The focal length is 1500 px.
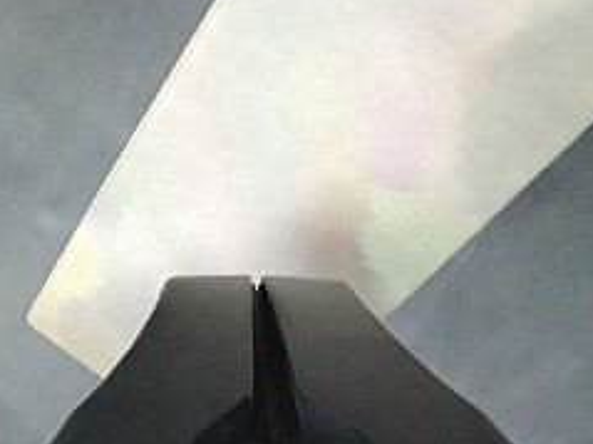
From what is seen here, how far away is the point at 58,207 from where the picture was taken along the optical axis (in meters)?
0.535

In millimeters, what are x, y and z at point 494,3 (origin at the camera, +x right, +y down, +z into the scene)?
(26, -28, 197)

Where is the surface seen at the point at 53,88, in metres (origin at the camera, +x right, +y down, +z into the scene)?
(-0.080, -0.044, 0.492)

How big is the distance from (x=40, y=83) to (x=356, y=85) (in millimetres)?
293

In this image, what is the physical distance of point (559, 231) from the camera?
1.424 feet

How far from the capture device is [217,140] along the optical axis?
23.8 cm

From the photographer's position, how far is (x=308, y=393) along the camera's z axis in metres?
0.156

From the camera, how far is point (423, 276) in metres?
0.241

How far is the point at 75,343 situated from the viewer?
297mm

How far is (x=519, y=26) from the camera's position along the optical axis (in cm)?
19.9

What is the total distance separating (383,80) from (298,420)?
2.62 inches

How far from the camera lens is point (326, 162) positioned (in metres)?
0.231

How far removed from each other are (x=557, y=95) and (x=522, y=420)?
0.307 metres

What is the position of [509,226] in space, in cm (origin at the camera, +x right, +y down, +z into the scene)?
(6.2, 0.1, 44.2)

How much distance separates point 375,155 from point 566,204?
0.210 m

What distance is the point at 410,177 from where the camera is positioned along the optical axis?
0.226 metres

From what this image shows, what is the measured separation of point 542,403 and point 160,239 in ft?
0.832
